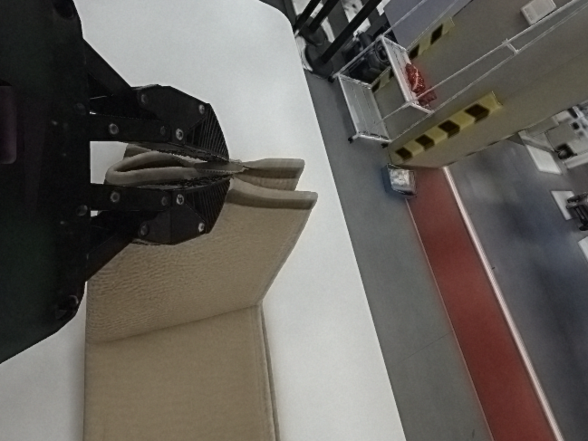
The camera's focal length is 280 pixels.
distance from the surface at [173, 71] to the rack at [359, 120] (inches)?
roughly 68.1 inches

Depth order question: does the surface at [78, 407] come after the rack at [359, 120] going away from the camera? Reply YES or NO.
NO

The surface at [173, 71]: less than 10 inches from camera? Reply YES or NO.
NO

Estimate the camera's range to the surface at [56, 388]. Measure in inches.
It's 10.9 inches away.

